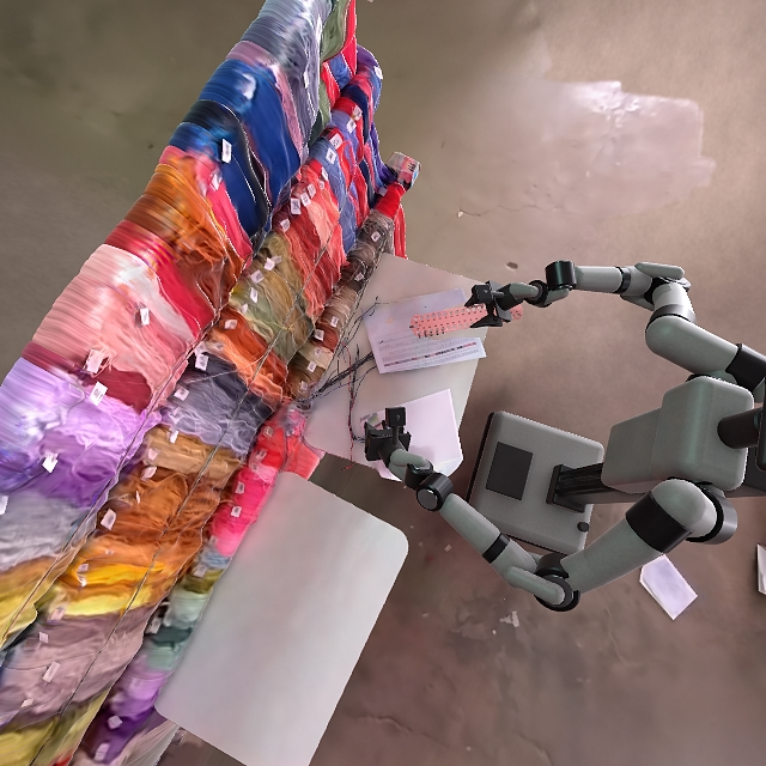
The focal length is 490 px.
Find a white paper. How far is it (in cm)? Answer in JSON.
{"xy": [678, 596], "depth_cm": 203.5}
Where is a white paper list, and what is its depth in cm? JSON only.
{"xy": [403, 346], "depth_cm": 132.3}
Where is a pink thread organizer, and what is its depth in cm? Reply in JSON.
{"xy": [447, 322], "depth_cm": 128.2}
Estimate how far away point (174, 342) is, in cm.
73.9
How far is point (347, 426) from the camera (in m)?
1.268
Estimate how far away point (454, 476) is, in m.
2.146
